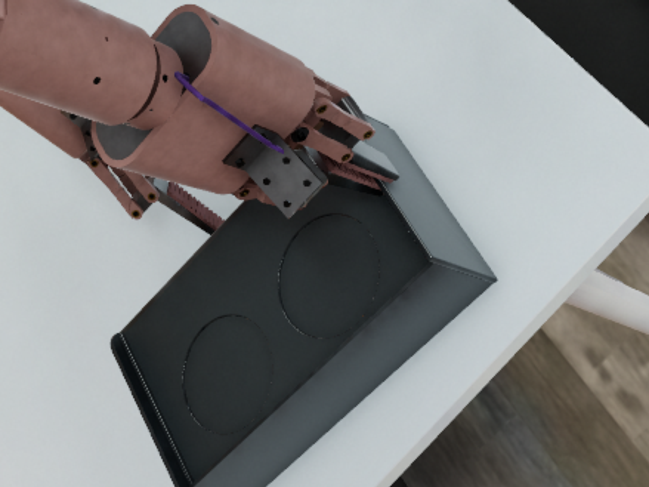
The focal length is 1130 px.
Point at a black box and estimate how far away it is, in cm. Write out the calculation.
Pixel: (256, 321)
Endpoints: (152, 436), (433, 185)
Size in pixels = sqrt((433 - 152)**2 + (436 - 185)**2) = 377 px
Real size ~ 26.0 cm
Distance = focal length * real size / size in pixels = 1130 * 26.0 / 377 = 77.9 cm
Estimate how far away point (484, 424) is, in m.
1.577
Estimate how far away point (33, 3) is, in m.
0.461
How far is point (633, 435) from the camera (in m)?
1.448
